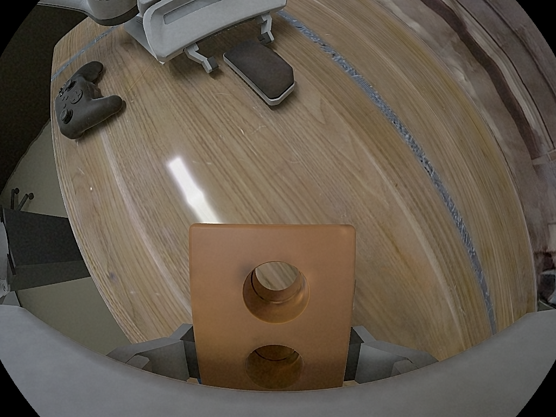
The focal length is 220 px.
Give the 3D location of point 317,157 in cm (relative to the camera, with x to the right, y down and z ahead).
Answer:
(4.6, -5.9, 24.6)

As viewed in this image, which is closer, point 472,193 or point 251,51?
point 251,51

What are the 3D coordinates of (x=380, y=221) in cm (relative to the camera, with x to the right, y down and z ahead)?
(12.4, 1.5, 24.3)

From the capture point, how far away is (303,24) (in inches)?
10.92

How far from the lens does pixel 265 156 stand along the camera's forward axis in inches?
9.51

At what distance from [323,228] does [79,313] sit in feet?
5.790

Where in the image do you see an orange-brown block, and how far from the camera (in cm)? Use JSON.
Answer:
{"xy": [232, 329], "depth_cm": 6.1}

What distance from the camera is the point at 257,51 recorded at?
233 millimetres

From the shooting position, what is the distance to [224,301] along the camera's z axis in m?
0.062

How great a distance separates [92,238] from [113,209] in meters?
0.054

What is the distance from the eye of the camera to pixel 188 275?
21.9cm

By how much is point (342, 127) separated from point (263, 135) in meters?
0.101

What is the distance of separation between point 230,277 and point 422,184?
292mm

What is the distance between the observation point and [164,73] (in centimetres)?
24.8

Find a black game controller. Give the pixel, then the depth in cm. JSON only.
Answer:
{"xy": [78, 101], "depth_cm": 18.9}

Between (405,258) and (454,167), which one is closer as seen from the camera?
(405,258)

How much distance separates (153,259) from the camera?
0.217 meters

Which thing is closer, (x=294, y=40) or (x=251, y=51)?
(x=251, y=51)

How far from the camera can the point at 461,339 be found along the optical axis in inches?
9.10
